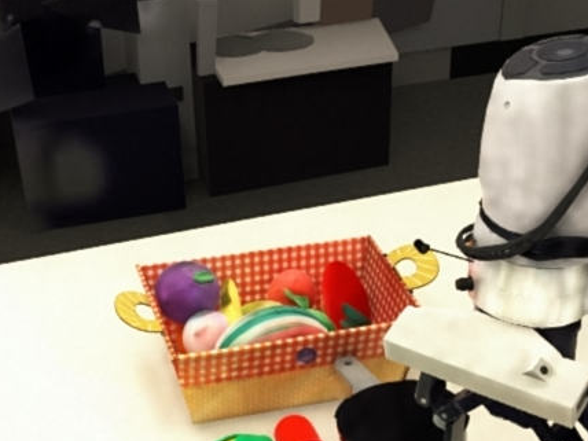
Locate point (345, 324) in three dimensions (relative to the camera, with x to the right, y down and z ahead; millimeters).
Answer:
(52, 106, 1099)

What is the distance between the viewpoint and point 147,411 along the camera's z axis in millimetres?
1104

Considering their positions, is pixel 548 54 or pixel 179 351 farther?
pixel 179 351

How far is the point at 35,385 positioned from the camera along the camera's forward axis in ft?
3.76

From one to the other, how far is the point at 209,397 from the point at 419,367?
0.38 meters

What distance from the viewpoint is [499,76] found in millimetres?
699

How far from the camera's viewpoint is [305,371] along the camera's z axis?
1.07 m

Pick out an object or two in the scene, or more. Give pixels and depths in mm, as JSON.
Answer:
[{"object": "toy watermelon slice", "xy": [274, 327], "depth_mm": 1044}, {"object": "round purple toy", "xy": [183, 290], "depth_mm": 1108}]

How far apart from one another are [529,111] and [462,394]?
258mm

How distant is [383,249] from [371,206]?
0.385 ft

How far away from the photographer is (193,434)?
1.07 metres

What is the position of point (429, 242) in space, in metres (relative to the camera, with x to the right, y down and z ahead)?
(0.172, 0.029, 1.403)

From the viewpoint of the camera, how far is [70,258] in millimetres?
1385

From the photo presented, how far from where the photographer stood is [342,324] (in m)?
1.10

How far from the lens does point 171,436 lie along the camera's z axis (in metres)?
1.07

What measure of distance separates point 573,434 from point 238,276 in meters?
0.48
